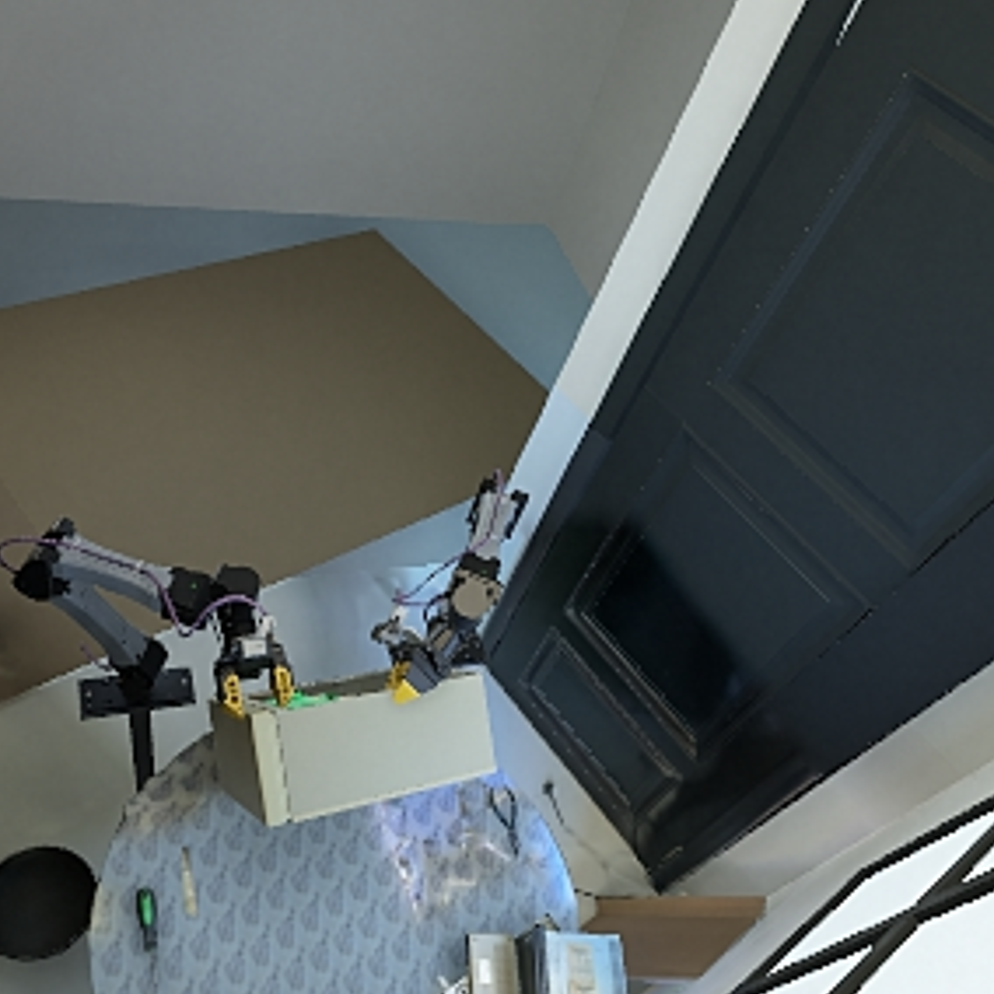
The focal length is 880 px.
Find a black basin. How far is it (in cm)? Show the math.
Position in the image: (12, 908)
Endpoints: (36, 847), (36, 962)
Apparent size = 962 − 847 = 115 px
Real size ≈ 25.9 cm
Distance from the camera = focal length × real size ÷ apparent size = 880 × 25.9 ÷ 115 = 198.2 cm
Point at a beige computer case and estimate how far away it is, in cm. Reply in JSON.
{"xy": [264, 764], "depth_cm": 129.5}
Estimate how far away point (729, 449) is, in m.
1.749
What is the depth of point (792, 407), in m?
1.611
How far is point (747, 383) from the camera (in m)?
1.671
